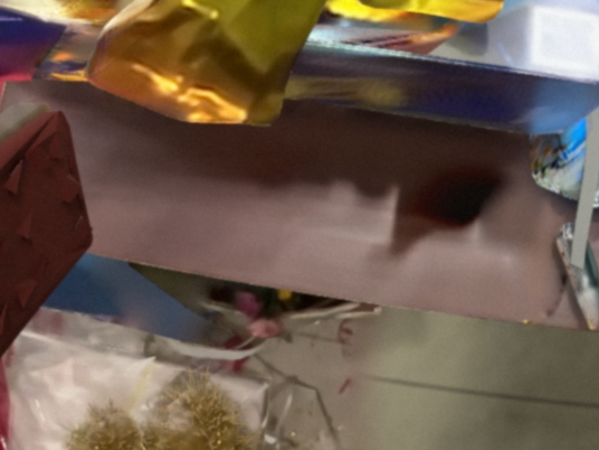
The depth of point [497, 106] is 18.7 centimetres.
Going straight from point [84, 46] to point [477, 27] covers 10.6 centimetres.
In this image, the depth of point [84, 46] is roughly 18.4 centimetres.
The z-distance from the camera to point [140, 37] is 14.0 centimetres.
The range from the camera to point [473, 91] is 17.6 centimetres.
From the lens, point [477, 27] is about 15.6 centimetres away.
